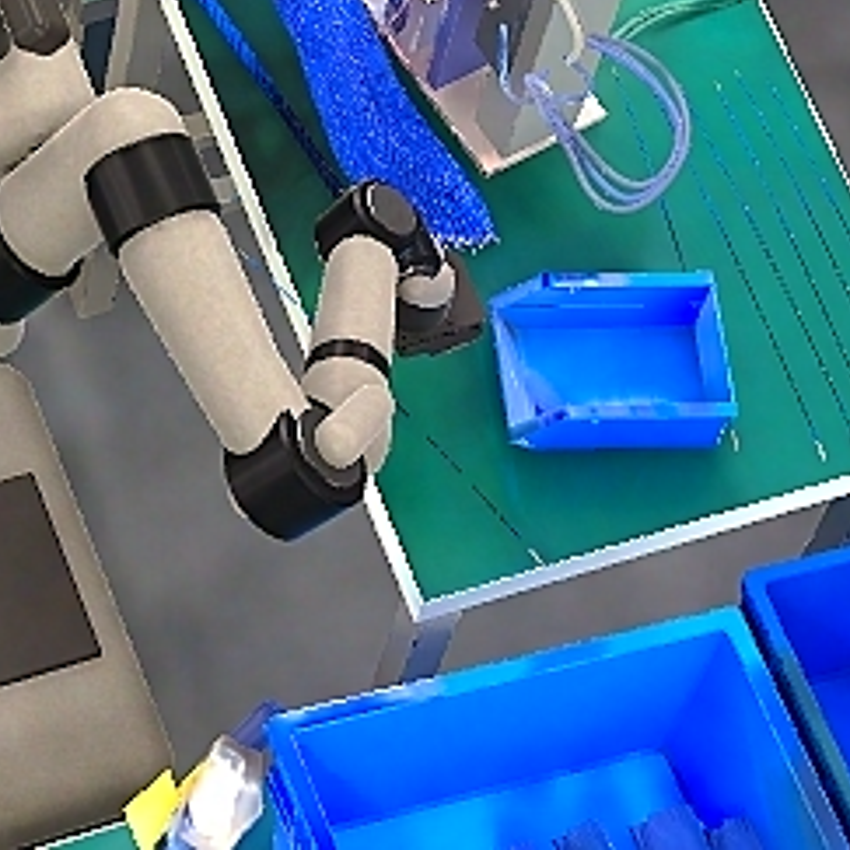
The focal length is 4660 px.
What is the width of the blue plastic bin at (669, 383) (meters)? Tell me briefly. I'd estimate 0.19 m.
The blue plastic bin at (669, 383) from the grey press machine at (515, 5), distance (meters)? Tell me briefly. Roughly 0.36 m.
Depth estimate for the blue plastic bin at (669, 383), please. [meters] Answer in a sentence. The camera is 3.89 m from the blue plastic bin at (669, 383).
